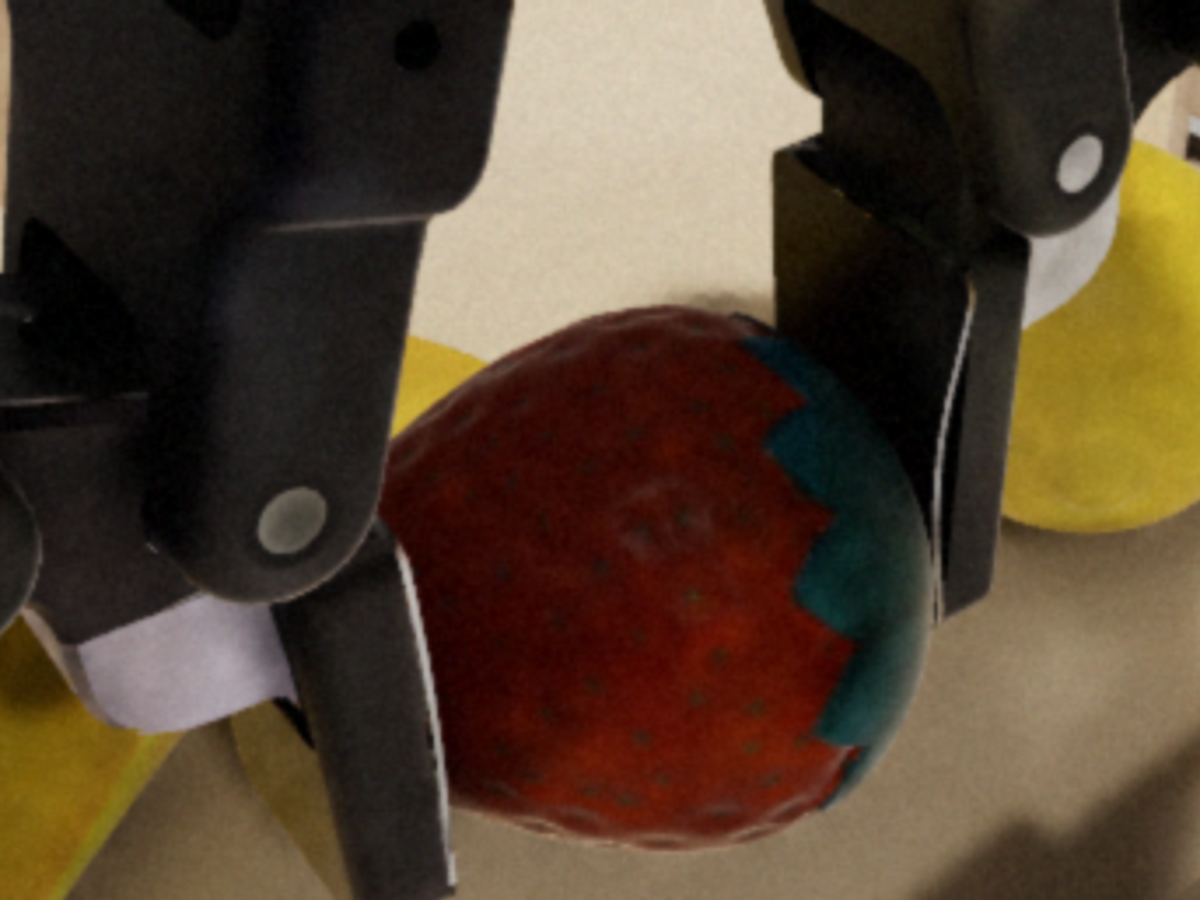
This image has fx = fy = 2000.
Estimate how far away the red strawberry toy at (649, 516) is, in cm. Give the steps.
Physical size: about 4.0 cm
Edges: (599, 315), (731, 847)
Size in pixels = sqrt((731 - 599)^2 + (847 - 315)^2) = 548 px
Distance from the camera = focal length * physical size / size in pixels = 2000 * 4.0 / 548 = 14.6 cm
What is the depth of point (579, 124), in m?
0.370
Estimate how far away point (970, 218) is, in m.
0.141
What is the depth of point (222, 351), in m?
0.101
